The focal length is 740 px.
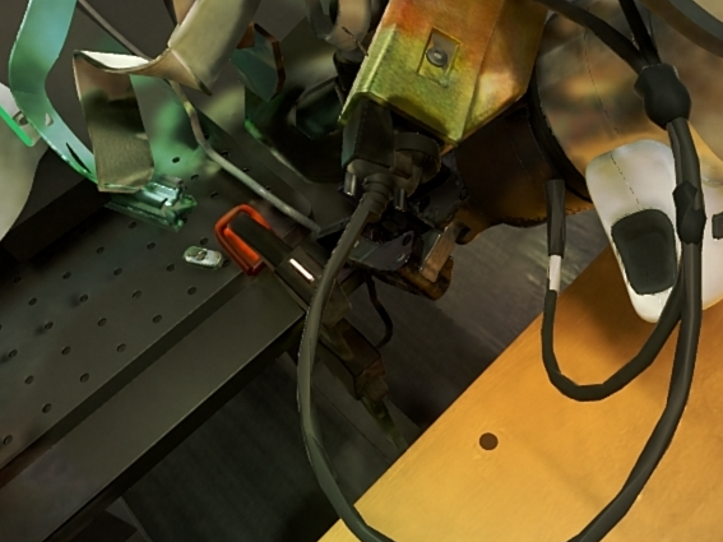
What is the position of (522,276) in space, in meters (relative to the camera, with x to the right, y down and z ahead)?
(0.302, 0.010, 1.390)

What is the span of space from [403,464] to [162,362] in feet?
0.543

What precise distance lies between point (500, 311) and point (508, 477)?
3.425 feet

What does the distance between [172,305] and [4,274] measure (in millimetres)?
131

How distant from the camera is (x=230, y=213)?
1.493 feet

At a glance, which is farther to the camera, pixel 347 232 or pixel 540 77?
pixel 540 77

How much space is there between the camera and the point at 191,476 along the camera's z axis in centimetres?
132.7

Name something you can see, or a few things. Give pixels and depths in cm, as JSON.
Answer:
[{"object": "clamp", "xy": [352, 355], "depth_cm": 45.6}, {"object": "slide nut", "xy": [211, 259], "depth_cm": 44.5}]

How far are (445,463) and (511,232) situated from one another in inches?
45.16

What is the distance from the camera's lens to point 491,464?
33.8 centimetres

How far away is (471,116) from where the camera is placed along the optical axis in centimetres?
24.2

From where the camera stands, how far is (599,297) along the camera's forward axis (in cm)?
37.1

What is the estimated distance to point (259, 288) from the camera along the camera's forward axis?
0.448 m

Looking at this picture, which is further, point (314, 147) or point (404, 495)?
point (314, 147)

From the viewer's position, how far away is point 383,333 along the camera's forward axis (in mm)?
1394

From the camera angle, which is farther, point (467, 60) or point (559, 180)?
point (559, 180)

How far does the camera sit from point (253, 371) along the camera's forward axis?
431mm

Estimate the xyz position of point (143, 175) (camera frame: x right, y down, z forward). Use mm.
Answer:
(-132, -58, 451)
